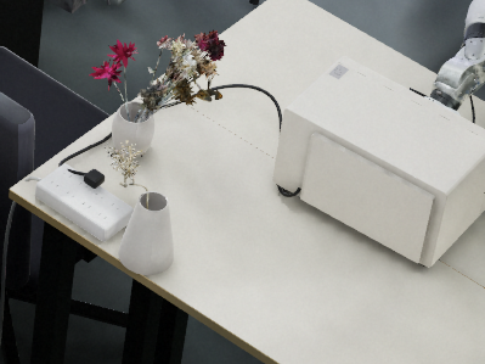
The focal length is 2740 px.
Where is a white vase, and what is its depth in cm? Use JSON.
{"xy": [141, 255], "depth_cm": 440.4}
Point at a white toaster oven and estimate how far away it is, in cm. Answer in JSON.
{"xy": [364, 140], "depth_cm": 443.7}
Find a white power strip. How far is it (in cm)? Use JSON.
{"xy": [77, 203], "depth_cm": 448.9}
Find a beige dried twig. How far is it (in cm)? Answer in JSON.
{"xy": [125, 169], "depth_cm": 446.0}
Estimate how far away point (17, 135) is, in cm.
455.0
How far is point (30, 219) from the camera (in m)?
4.725
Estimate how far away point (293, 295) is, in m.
4.422
